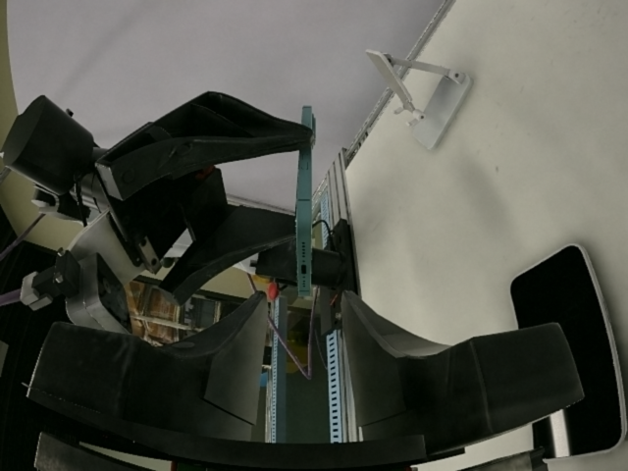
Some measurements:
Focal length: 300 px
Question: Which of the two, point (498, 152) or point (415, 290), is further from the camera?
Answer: Point (415, 290).

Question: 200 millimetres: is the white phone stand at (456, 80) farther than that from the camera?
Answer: Yes.

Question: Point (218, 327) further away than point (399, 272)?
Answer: No.

